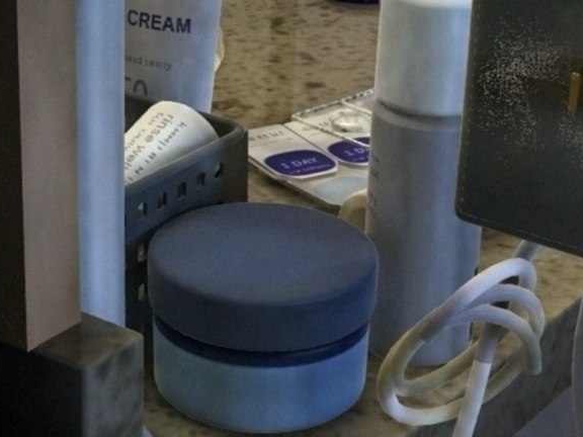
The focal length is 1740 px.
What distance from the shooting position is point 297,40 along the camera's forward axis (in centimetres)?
83.9

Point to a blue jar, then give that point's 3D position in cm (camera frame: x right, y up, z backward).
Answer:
(281, 276), at (-0.3, -1.7, -50.4)

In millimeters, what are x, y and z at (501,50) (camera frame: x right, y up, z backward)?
(35, 28, -294)

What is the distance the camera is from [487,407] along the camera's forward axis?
1.832 feet

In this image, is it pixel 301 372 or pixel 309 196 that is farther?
pixel 309 196

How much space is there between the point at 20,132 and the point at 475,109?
11.0 cm

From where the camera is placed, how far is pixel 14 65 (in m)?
0.36

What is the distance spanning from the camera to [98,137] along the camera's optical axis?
0.44 meters

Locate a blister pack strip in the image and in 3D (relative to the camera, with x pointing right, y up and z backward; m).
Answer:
[344,117], at (0.022, 0.041, -0.718)

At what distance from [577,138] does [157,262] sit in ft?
0.76

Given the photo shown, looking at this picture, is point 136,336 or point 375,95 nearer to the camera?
point 136,336

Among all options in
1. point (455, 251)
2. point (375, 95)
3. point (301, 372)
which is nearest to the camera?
point (301, 372)

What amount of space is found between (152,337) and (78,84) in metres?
0.13

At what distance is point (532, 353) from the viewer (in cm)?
37.2

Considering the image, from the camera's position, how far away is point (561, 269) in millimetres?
621

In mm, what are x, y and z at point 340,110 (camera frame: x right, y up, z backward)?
(21, 46, -738)

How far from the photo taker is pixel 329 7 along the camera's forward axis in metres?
0.89

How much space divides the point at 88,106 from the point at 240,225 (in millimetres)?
107

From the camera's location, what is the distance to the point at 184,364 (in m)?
0.51
